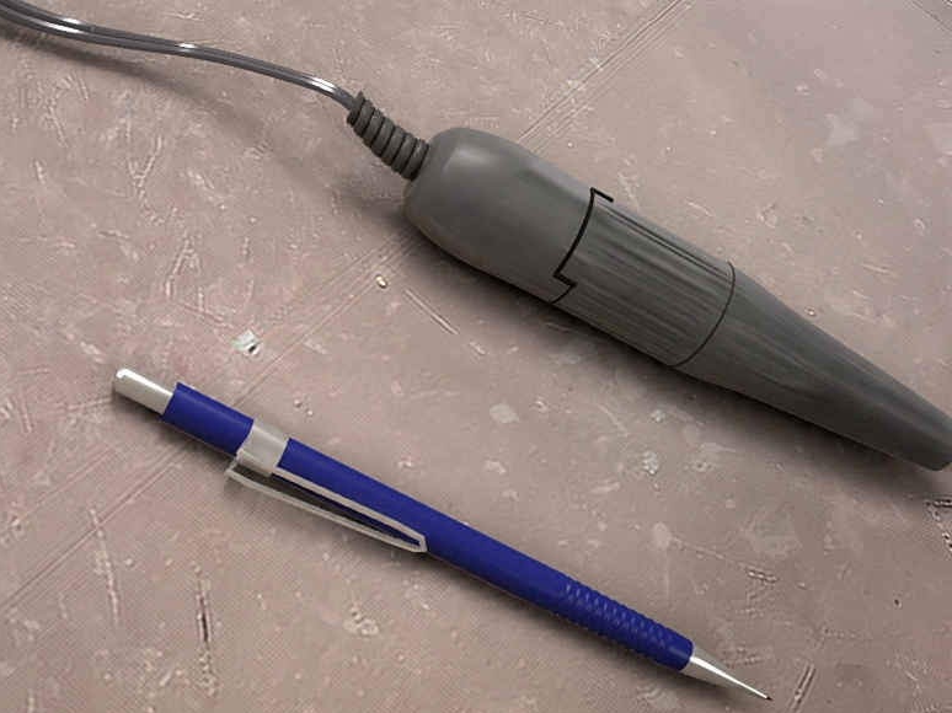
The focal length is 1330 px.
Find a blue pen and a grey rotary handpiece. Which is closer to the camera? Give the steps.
Blue pen: pixel (271, 446), depth ≈ 27.2 cm
Grey rotary handpiece: pixel (706, 312), depth ≈ 31.3 cm
Depths: 27.2 < 31.3
Answer: blue pen
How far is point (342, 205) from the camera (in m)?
0.320
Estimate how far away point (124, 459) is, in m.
0.270
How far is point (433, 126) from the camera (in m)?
0.343
